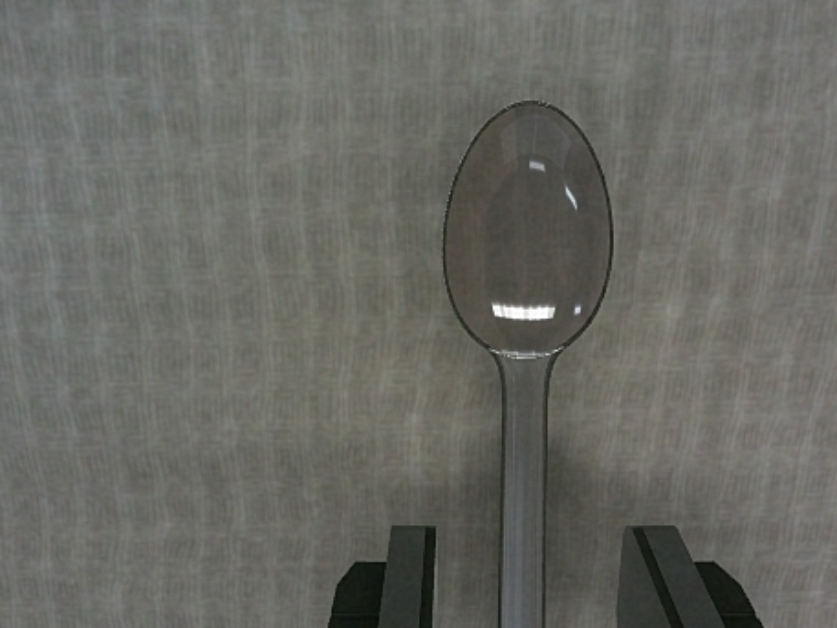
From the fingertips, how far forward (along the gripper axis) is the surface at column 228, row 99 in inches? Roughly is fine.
2 inches
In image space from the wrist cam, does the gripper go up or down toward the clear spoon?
up
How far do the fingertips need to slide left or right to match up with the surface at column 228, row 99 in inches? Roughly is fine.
2 inches left
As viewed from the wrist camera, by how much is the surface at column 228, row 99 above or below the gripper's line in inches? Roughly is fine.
3 inches up
